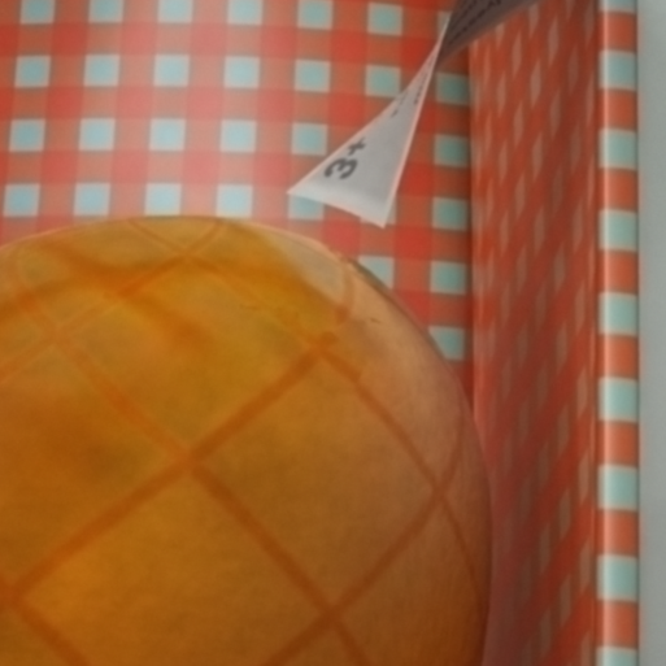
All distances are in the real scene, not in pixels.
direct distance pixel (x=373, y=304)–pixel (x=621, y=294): 3.1 cm
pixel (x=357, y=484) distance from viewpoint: 31.4 cm
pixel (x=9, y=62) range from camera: 43.8 cm
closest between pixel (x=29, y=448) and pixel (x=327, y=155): pixel (x=29, y=448)
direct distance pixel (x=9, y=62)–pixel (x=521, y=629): 13.4 cm
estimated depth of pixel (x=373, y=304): 33.2 cm
